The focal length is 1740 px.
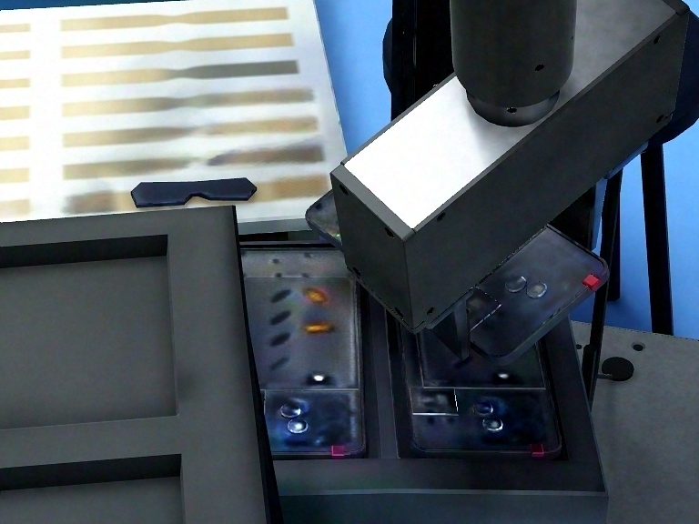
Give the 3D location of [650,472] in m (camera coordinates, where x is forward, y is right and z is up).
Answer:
(1.435, 0.248, -0.174)

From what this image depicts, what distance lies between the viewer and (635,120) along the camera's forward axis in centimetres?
74.3

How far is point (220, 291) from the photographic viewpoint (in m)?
0.669

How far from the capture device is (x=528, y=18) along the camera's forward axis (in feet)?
2.005

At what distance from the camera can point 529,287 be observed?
0.830 metres

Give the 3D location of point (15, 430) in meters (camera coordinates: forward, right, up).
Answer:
(0.612, -0.118, -0.059)

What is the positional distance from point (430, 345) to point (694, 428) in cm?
62.4

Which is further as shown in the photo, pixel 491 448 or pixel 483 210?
pixel 491 448

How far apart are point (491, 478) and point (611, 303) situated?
1.257 meters

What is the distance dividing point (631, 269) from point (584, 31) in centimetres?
143.9

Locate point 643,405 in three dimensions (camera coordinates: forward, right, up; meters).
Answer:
(1.494, 0.252, -0.123)

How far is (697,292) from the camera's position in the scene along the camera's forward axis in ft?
6.829

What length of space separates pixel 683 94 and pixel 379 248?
0.958 metres

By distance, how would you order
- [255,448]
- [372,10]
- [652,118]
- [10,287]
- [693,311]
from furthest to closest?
[372,10], [693,311], [652,118], [10,287], [255,448]

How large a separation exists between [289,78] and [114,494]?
1.791 feet

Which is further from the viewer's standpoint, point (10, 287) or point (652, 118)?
point (652, 118)

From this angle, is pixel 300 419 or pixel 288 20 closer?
pixel 300 419

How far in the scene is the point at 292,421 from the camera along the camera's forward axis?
2.821 ft

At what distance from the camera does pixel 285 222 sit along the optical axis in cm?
101.0

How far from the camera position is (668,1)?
70.3cm

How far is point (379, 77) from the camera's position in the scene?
7.973ft

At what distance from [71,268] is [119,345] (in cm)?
5.1

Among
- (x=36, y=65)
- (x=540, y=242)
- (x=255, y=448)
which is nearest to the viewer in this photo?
(x=255, y=448)
